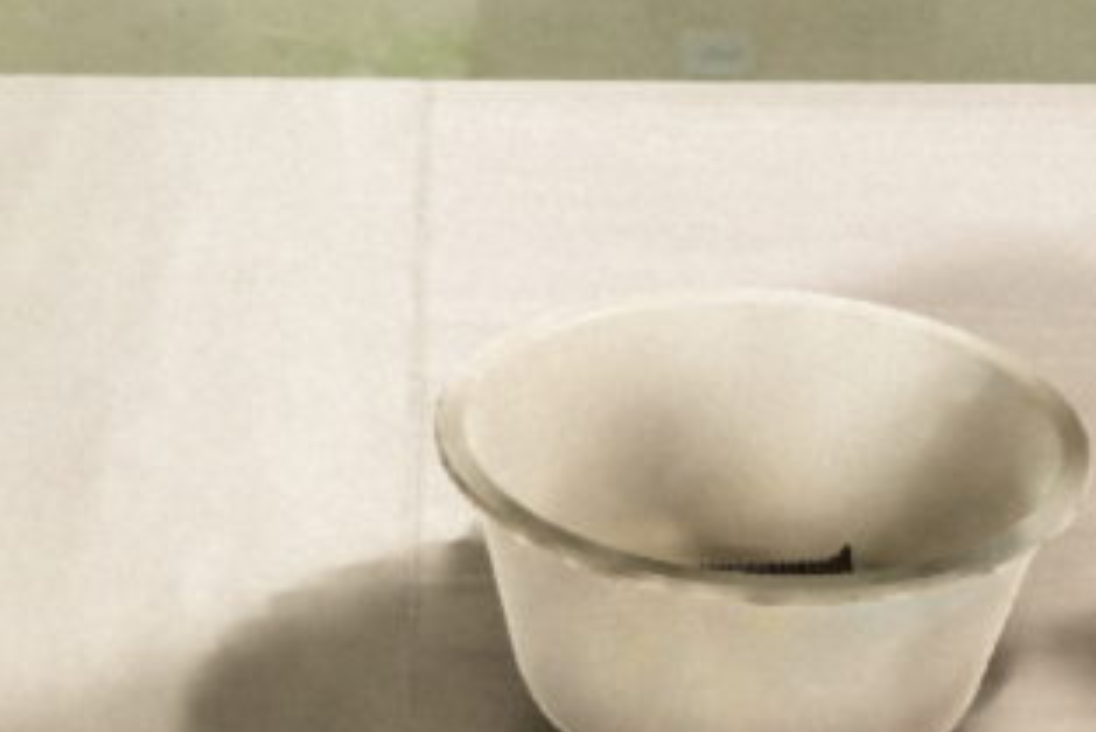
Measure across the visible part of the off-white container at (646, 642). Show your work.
Physical size ≈ 7.1 cm
Edges: (490, 548), (1039, 548)
Size in pixels = 1039 - 490 = 549 px
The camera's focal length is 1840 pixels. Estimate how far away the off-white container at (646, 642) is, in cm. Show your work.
Distance from the camera = focal length × physical size / size in pixels = 1840 × 7.1 / 549 = 23.8 cm
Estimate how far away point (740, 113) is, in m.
0.522
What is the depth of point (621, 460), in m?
0.295
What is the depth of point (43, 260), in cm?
41.0
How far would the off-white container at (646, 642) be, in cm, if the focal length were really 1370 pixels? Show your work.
Distance from the camera = focal length × physical size / size in pixels = 1370 × 7.1 / 549 = 17.7 cm
